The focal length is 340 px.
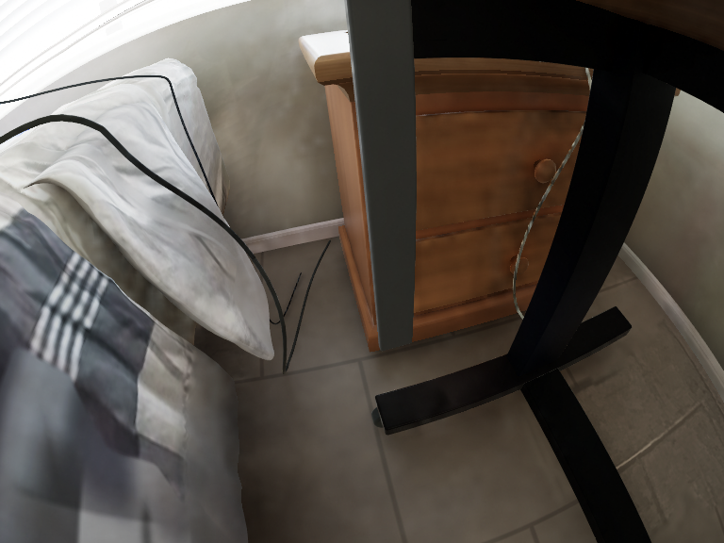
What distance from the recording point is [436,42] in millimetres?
179

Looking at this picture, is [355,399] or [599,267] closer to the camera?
[599,267]

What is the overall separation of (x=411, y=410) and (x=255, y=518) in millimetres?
369

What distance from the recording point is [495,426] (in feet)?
1.937

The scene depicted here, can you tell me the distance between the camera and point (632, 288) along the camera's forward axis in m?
0.786

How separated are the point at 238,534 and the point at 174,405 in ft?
0.494

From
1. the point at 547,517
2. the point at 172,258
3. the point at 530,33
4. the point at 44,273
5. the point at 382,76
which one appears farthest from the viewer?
the point at 547,517

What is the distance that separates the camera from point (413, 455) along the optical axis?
571 mm

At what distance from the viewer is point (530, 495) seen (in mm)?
476

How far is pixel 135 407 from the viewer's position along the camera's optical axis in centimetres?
20.4

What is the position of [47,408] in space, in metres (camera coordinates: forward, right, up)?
(0.124, -0.187, -0.082)

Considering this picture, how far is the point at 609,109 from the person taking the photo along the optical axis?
9.20 inches

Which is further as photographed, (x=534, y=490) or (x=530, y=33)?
(x=534, y=490)

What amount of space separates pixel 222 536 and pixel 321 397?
0.451 m

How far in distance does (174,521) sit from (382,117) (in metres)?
0.307

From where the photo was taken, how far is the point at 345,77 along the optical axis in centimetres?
30.5

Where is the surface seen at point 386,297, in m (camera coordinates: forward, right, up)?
(0.147, 0.011, -0.011)

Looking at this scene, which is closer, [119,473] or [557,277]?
[119,473]

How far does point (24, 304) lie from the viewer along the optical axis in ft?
0.428

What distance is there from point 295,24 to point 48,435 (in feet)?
2.742

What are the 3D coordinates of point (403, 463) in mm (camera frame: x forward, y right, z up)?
(562, 78, -364)

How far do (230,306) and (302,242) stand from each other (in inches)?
26.79

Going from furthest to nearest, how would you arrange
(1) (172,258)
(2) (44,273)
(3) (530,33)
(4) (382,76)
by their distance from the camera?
(1) (172,258)
(3) (530,33)
(2) (44,273)
(4) (382,76)
